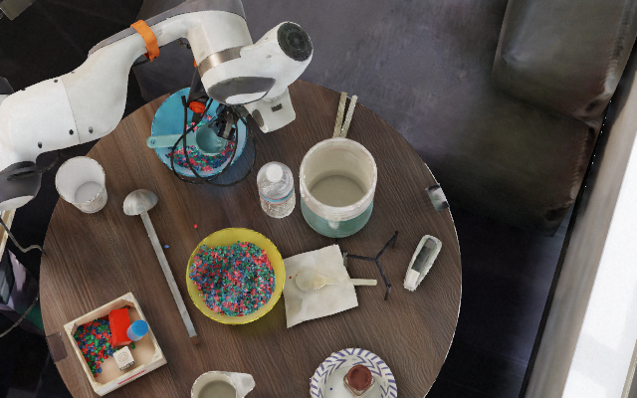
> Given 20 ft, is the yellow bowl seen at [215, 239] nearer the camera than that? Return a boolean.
True
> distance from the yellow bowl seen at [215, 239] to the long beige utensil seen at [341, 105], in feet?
Around 1.2 ft.
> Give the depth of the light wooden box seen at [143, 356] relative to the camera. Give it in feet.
Around 7.8 ft.
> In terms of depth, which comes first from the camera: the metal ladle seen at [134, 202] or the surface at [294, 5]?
The metal ladle seen at [134, 202].
